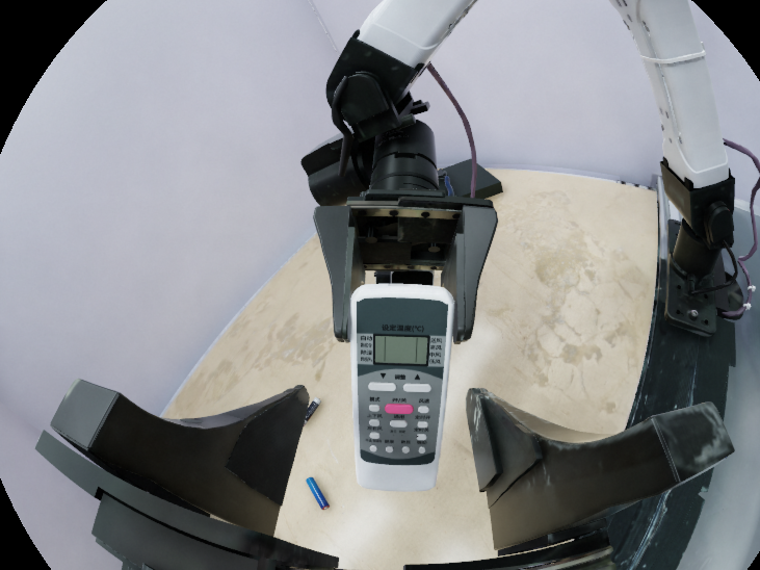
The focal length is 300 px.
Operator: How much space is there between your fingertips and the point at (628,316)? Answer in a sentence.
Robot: Measured from the fingertips, the point at (628,316) is 314 millimeters away.
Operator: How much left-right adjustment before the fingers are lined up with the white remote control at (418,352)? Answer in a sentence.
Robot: To line the gripper up with the white remote control, it needs to move 16 millimeters right.
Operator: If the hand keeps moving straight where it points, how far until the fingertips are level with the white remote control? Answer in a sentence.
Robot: The fingertips would draw level with the white remote control after a forward move of 20 millimeters.
